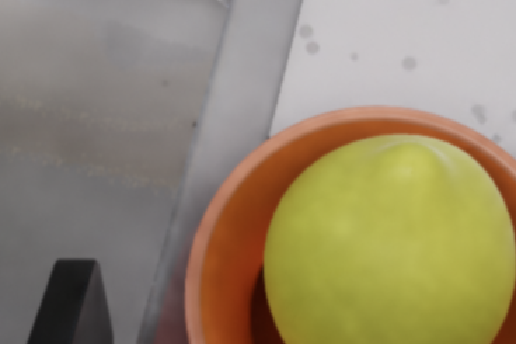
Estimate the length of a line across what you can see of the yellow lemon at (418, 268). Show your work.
Physical span ~ 3.5 cm
Endpoints: (263, 268), (515, 268)
Span in the image = 515 - 263 = 252 px
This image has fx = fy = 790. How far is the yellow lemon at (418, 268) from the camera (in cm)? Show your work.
Distance from the camera = focal length * physical span / span in the image = 790 * 3.5 / 252 = 11.0 cm
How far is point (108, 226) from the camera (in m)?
0.225
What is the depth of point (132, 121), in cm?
23.3
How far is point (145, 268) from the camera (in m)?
0.222
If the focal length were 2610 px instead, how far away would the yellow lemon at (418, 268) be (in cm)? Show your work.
Distance from the camera = focal length * physical span / span in the image = 2610 * 3.5 / 252 = 36.2 cm
